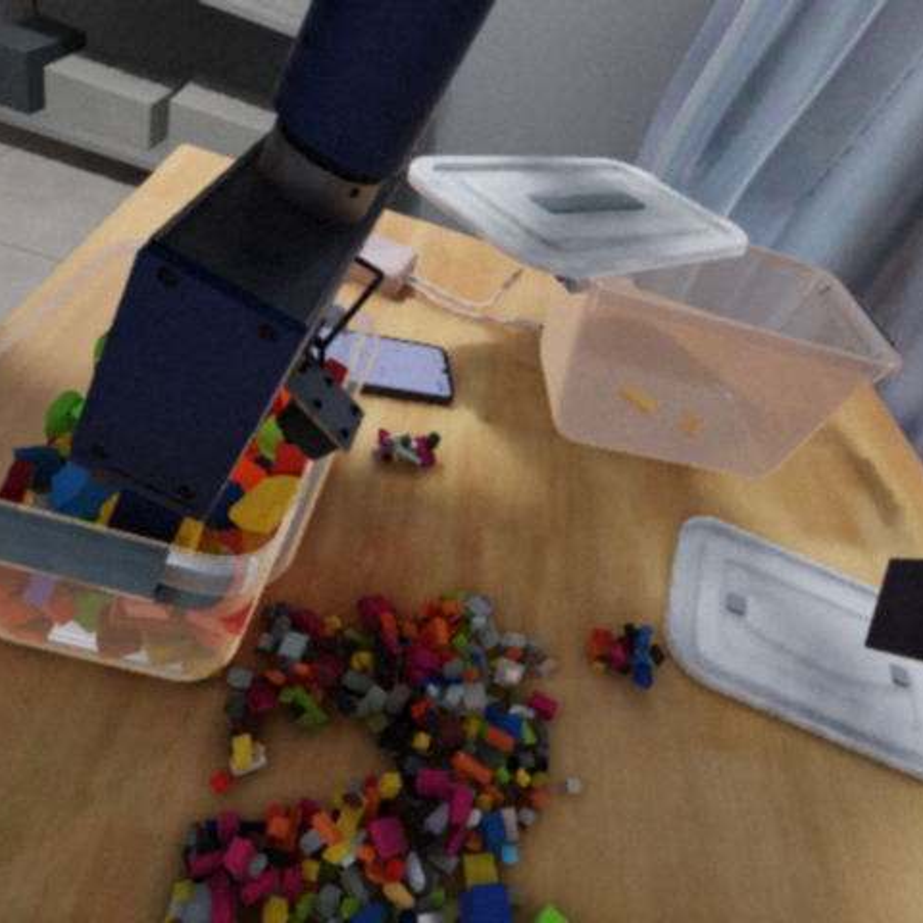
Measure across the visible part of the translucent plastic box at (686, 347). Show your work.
Physical span ≈ 28.8 cm
Edge pixels: (546, 318), (864, 384)
Span in pixels = sqrt((864 - 546)^2 + (384 - 318)^2) = 325 px
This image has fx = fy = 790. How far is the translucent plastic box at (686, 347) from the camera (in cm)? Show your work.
Depth = focal length * physical span / span in pixels = 790 * 28.8 / 325 = 70.0 cm
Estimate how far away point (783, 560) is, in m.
0.687
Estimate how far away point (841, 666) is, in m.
0.602
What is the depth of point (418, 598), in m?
0.521
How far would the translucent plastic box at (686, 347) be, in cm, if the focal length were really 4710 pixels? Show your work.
Depth = focal length * physical span / span in pixels = 4710 * 28.8 / 325 = 417.4 cm
